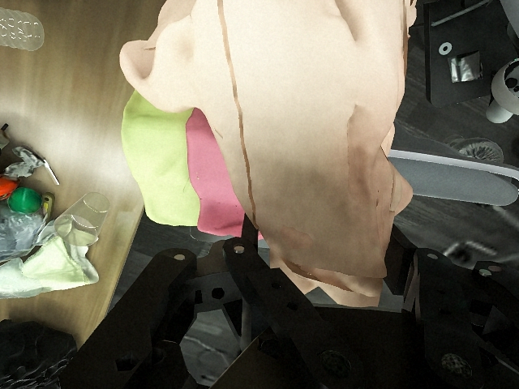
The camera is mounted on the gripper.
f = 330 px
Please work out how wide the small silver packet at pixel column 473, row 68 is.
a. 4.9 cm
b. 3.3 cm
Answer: a.
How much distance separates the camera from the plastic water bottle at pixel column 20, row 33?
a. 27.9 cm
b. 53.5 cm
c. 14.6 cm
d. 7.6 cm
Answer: b.
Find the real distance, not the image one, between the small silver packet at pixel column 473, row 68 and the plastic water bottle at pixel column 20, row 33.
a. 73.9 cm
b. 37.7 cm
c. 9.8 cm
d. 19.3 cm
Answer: a.
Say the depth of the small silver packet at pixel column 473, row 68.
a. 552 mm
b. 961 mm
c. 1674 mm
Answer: a.
